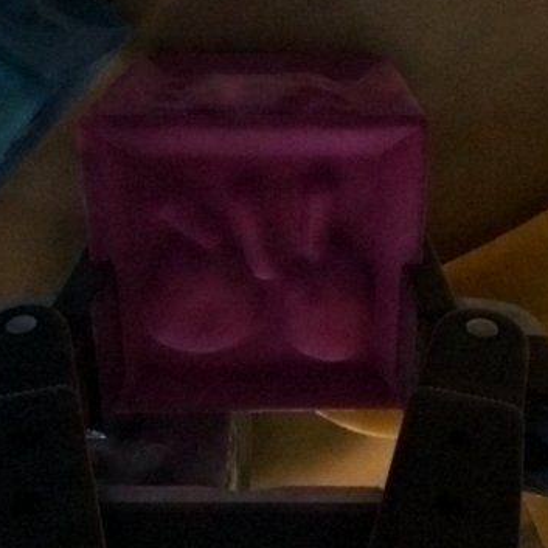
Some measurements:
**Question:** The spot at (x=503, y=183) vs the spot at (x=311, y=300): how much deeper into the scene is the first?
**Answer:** 4.7 centimeters.

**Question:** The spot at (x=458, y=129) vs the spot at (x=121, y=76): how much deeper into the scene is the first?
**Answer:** 3.0 centimeters.

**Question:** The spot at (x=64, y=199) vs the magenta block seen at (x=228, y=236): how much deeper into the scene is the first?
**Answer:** 5.1 centimeters.

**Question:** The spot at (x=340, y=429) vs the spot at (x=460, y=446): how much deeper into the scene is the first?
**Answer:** 13.2 centimeters.

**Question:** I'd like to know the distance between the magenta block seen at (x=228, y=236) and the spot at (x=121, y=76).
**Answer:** 3.9 centimeters.

